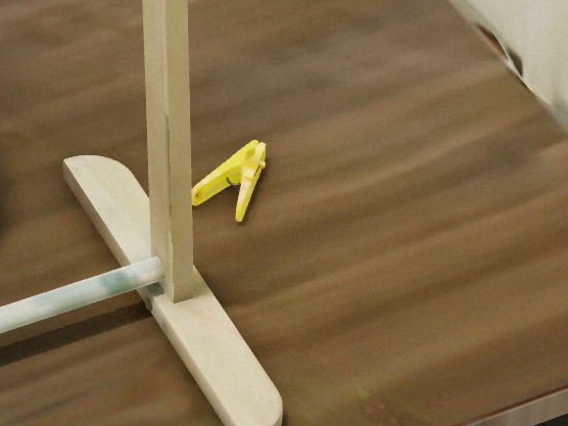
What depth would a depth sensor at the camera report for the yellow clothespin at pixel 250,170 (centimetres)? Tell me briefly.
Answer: Somewhere near 188 centimetres.
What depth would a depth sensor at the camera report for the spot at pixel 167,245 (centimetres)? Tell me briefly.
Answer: Somewhere near 177 centimetres.
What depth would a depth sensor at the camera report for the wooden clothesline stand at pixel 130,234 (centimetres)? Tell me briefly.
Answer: Somewhere near 183 centimetres.
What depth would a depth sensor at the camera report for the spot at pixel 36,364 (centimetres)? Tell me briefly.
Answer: Somewhere near 178 centimetres.
